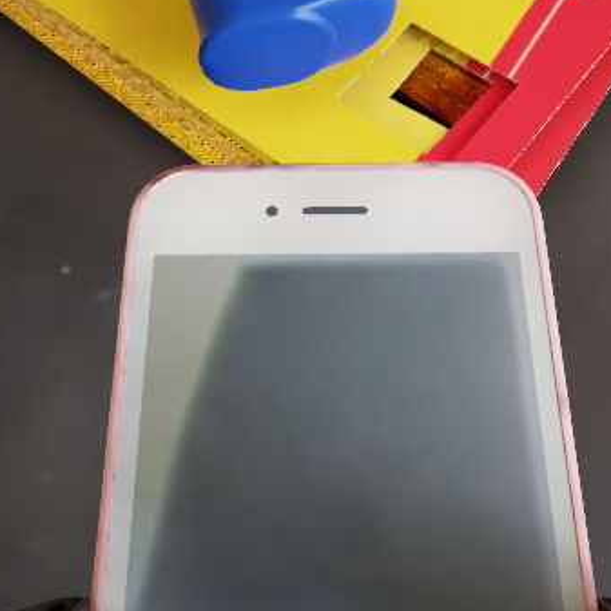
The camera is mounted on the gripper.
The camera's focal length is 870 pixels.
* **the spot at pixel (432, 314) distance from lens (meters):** 0.136
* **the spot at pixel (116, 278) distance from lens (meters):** 0.236
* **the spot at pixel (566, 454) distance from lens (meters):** 0.126
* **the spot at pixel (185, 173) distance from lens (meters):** 0.147
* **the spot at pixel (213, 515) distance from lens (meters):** 0.124
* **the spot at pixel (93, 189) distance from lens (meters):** 0.249
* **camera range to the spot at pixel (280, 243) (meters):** 0.141
